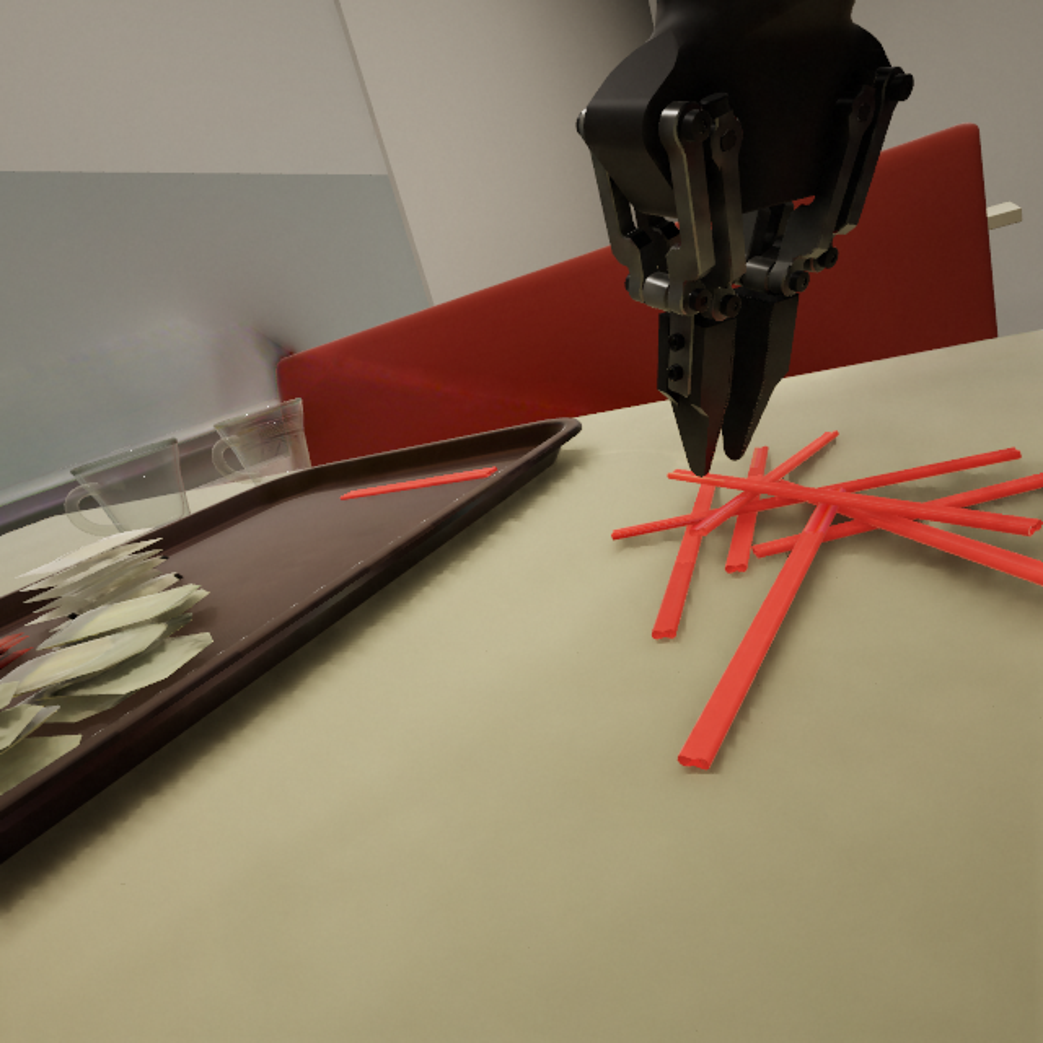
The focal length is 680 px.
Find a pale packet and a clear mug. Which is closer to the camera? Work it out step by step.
Pale packet: pixel (33, 680), depth ≈ 23.6 cm
Clear mug: pixel (263, 437), depth ≈ 63.3 cm
Depths: 23.6 < 63.3
Answer: pale packet
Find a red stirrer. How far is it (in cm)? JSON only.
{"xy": [887, 507], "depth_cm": 19.4}
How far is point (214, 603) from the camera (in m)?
0.33
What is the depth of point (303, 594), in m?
0.30
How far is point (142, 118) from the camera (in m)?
1.46
